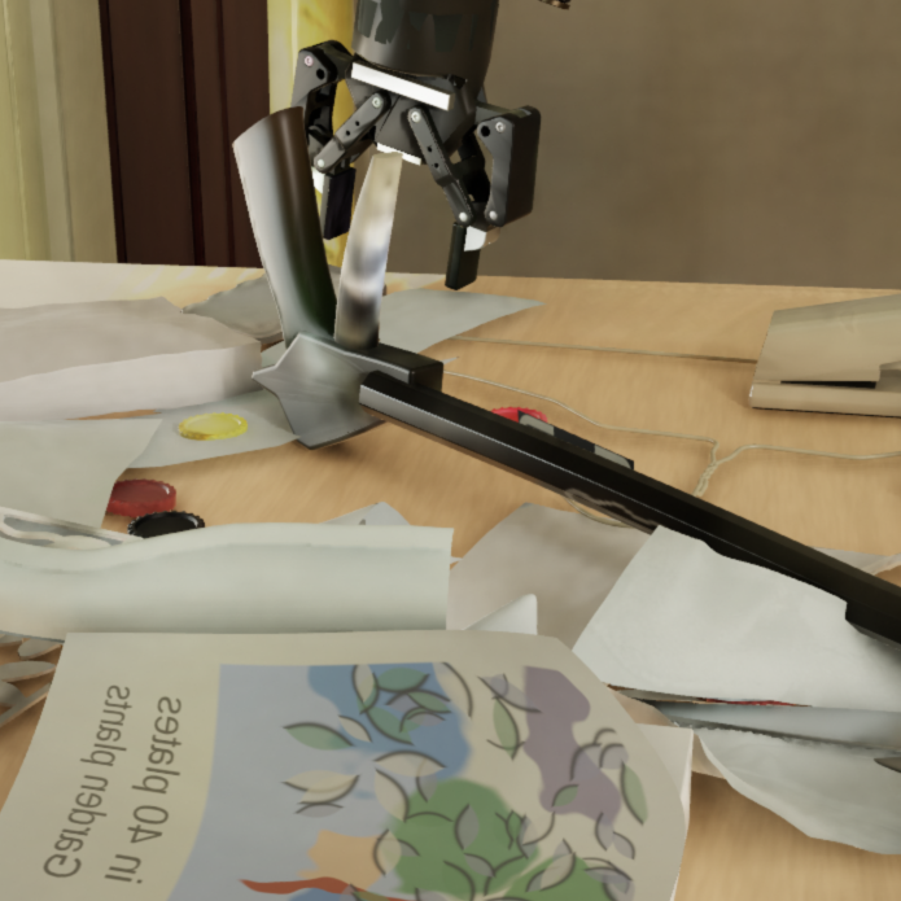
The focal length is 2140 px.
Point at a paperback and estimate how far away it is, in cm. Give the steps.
Pixel: (376, 838)
Edges: (15, 781), (680, 866)
Span in pixels = √((680 - 15)² + (866 - 781)²) = 670 px
Real span ≈ 19.9 cm
Depth = focal length × real span / span in pixels = 2140 × 19.9 / 670 = 63.6 cm
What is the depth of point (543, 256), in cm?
279.8
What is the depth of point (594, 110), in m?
2.705
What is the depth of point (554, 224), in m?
2.778
